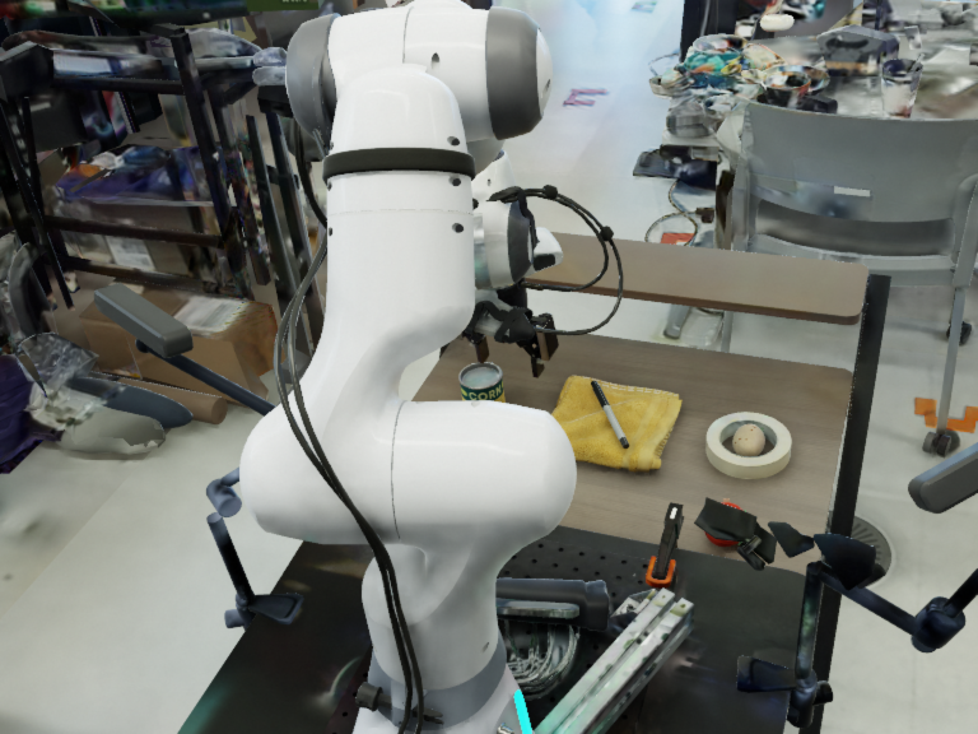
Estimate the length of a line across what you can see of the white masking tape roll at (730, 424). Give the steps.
Physical span ≈ 11.1 cm
Opposite edges: (706, 442), (790, 449)
Span in the image = √((790 - 706)² + (449 - 442)²) = 84 px
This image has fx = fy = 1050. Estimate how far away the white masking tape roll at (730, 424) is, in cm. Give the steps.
Depth = focal length × physical span / span in the image = 1050 × 11.1 / 84 = 138.8 cm
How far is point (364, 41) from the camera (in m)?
0.822
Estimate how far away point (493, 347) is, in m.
1.713
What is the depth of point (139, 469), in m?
2.641
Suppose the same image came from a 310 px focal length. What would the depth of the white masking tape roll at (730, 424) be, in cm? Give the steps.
Depth = focal length × physical span / span in the image = 310 × 11.1 / 84 = 41.0 cm
